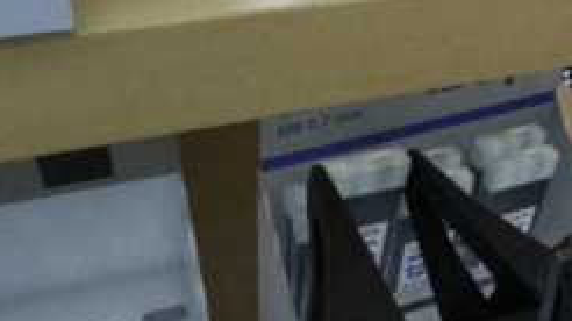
Estimate how far from the lens the spot at (147, 163) is. (Unit: inches) Roughly is fine. Leave out the unit.

12

Checking: how far is the spot at (484, 117) from my camera right now (inches)? Roughly is fine. Leave out the unit.

12

Could you estimate how far the spot at (449, 161) is from the camera (inches)? Roughly is fine. Leave out the unit.

12

Estimate the distance from the camera to the spot at (54, 210). (Unit: inches) Roughly is fine. Leave out the unit.

12

